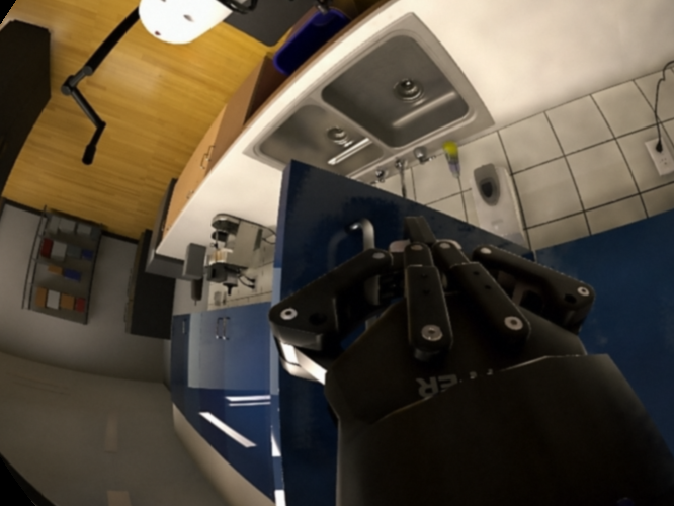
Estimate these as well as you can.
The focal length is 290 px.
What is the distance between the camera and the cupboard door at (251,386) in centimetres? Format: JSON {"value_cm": 104.5}
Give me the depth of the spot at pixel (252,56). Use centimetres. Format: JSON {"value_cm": 141.2}
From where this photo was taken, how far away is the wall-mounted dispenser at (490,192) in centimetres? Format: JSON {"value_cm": 76.8}
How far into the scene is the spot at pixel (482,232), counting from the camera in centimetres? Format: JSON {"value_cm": 33.6}
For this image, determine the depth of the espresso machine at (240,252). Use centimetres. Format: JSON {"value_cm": 162.4}
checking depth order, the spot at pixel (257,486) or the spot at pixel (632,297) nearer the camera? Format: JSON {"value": "spot at pixel (632,297)"}
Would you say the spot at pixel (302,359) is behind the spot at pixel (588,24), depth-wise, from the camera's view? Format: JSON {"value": false}
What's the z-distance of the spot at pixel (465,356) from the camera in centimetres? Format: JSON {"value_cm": 6.9}
